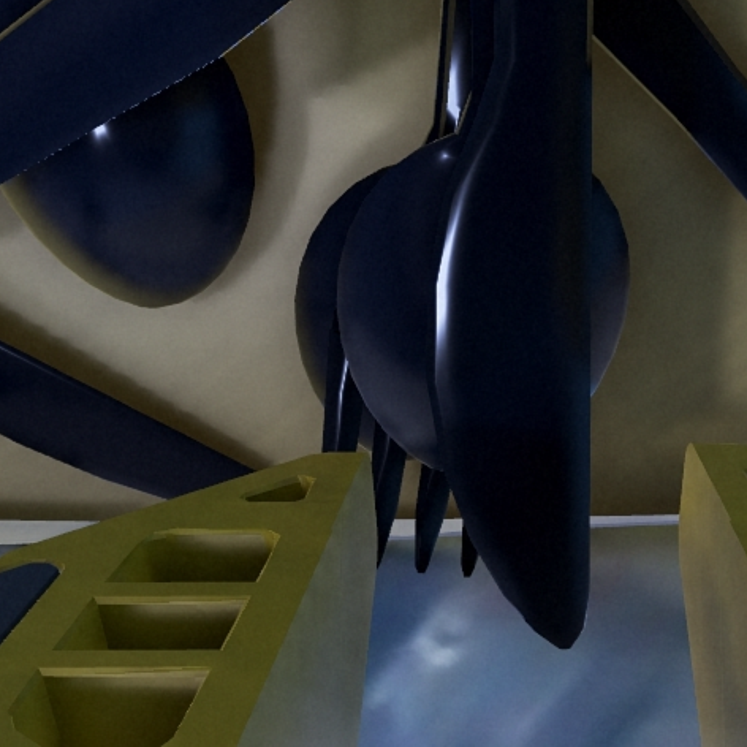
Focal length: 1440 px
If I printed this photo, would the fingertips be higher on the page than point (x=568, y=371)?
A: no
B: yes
A
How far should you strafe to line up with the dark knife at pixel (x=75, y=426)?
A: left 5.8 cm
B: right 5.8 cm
A
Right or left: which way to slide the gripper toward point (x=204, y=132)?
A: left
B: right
A
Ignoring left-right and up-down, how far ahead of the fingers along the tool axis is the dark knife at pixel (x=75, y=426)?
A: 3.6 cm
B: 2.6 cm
A
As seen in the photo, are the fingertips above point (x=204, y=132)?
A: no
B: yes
A
